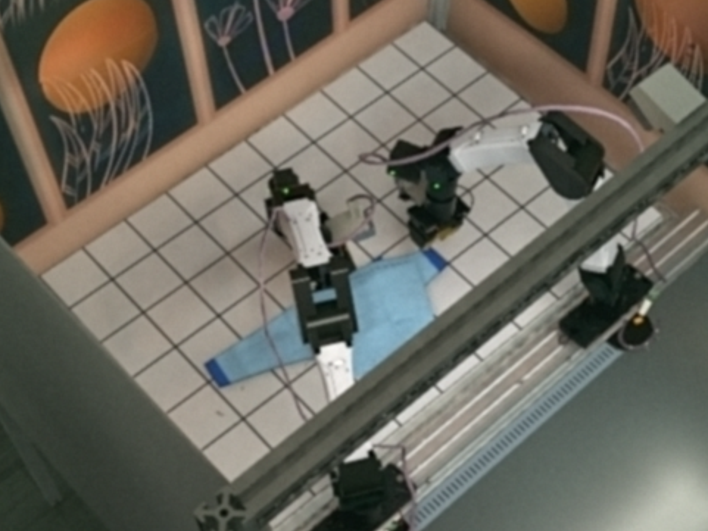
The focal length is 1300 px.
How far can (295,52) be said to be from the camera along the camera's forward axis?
262.5 cm

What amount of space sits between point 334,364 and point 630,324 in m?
0.657

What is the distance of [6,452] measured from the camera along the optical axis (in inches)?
123.49

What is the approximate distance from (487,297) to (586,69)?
4.634 ft

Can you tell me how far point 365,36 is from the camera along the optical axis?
2766 mm

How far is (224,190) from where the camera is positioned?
2600 millimetres

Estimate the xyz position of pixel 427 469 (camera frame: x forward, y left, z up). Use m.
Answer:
(2.246, -0.128, -0.356)

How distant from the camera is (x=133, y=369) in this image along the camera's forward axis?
2.377 metres

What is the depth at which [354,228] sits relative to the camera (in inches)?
90.90

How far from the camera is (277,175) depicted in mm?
2279

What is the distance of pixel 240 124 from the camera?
265.2cm

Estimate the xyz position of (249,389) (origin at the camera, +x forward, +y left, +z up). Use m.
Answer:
(2.347, 0.188, -0.224)

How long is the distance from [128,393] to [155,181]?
1303mm

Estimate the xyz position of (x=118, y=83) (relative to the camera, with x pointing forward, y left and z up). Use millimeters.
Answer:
(2320, 414, 320)

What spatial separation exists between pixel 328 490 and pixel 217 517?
3.653 ft

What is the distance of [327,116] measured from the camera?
106.21 inches
